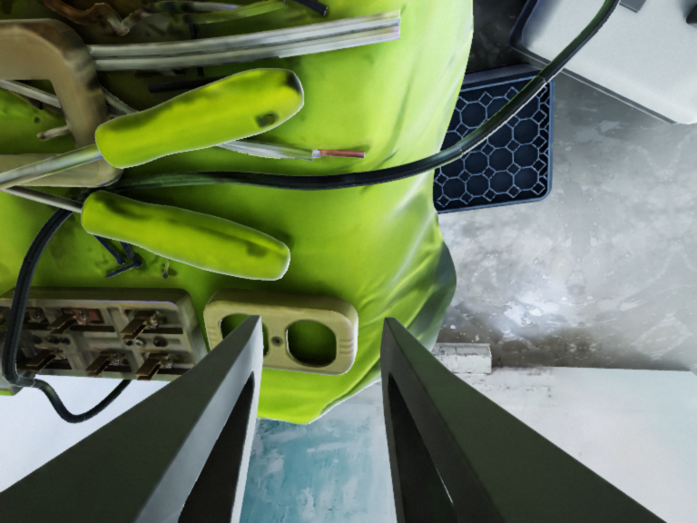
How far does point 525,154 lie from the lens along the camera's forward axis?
1030mm

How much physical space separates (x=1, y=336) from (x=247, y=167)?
190 millimetres

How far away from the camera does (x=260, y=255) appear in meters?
0.197

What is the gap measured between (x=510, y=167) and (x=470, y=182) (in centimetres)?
10.2

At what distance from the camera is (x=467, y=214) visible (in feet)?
4.375

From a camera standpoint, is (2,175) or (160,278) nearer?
(2,175)

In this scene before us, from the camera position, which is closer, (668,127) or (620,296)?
(668,127)

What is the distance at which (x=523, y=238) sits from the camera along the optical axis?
52.99 inches

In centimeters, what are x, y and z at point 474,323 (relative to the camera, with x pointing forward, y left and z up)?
(152.9, -46.2, -22.8)

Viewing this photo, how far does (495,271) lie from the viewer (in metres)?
1.415

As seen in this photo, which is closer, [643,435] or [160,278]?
[160,278]

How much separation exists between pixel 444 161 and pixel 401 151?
3.7 centimetres

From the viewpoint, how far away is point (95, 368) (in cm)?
25.0

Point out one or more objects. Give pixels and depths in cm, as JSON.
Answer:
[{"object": "cream double socket cover plate", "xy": [287, 313], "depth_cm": 22.1}, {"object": "green handled screwdriver", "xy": [202, 115], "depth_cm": 16.4}, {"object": "wire offcut", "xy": [306, 156], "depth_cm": 18.7}, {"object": "black cord", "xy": [142, 181], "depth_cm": 20.4}, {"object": "white wire offcuts", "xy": [172, 54], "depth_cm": 17.5}]

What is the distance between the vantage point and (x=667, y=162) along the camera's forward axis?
1.180 meters

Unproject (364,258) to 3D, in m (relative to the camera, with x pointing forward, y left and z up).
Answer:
(0.227, -0.009, 0.002)

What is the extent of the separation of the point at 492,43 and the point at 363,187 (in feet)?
3.647

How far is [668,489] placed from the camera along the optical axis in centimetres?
120.0
